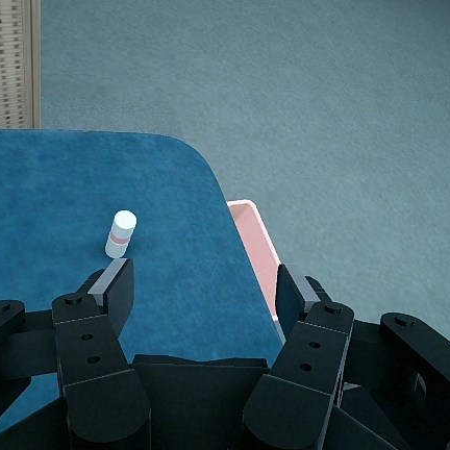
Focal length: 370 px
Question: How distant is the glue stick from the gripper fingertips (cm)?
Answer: 21.7

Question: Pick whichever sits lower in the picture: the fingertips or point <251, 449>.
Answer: point <251, 449>

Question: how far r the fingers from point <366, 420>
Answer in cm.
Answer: 44.0

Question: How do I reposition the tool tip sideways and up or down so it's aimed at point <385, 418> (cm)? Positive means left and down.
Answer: [-21.3, 27.4]

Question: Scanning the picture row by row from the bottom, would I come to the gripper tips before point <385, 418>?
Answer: no

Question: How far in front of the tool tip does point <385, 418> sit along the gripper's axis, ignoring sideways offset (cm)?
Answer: 23.3

